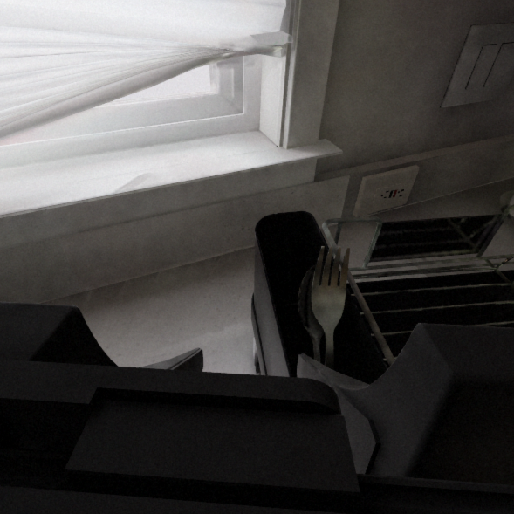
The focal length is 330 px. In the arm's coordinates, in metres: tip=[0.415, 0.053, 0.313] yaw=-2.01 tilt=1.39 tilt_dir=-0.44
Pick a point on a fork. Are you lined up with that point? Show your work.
Fork: pixel (332, 305)
Going straight down, the gripper lands at: (246, 490)
Gap right in the image ≈ 0.057 m
Gap up in the image ≈ 0.068 m
Image right, in the arm's axes = (cos(yaw), sin(yaw)) = (cos(-2.01), sin(-2.01)) = (-0.425, -0.905)
Image up, in the arm's axes = (-sin(yaw), cos(yaw)) = (0.905, -0.425)
Move = gap right × image right + gap up × image up = 0.057 × (-0.425, -0.905) + 0.068 × (0.905, -0.425) = (0.037, -0.080) m
Target = tip + move = (0.415, 0.053) + (0.037, -0.080) = (0.452, -0.027) m
Distance to move = √(0.037² + (-0.080)²) = 0.088 m
Lined up (within 0.02 m)? 0.088 ≥ 0.02, so no
